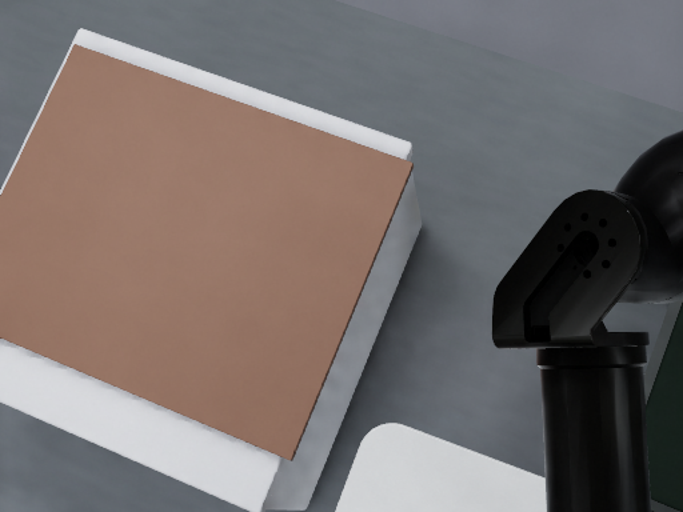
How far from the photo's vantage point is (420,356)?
77.31 inches

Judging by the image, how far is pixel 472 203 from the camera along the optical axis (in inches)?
79.58

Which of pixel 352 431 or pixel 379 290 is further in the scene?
pixel 352 431

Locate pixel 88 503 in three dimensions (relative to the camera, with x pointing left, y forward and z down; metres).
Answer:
(0.477, 1.976, 0.467)

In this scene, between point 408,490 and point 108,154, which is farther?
point 108,154

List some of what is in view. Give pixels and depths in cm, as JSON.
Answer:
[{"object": "brown board", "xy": [136, 260], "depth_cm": 158.1}]

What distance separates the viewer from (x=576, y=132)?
202.9 centimetres

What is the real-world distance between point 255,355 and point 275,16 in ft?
2.979

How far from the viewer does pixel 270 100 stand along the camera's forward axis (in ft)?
5.366

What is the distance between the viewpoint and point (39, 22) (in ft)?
7.328

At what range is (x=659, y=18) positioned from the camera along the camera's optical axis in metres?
2.064

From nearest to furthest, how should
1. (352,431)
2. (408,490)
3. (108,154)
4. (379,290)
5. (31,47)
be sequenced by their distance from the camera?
(408,490) < (108,154) < (379,290) < (352,431) < (31,47)

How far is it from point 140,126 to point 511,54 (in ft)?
2.680

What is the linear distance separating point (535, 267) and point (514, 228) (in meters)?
1.280

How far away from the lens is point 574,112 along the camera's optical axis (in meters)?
2.039

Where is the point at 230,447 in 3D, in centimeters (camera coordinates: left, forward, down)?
(16.1, 151.5, 27.7)

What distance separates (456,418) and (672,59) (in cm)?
81.5

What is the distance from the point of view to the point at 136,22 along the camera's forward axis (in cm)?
220.5
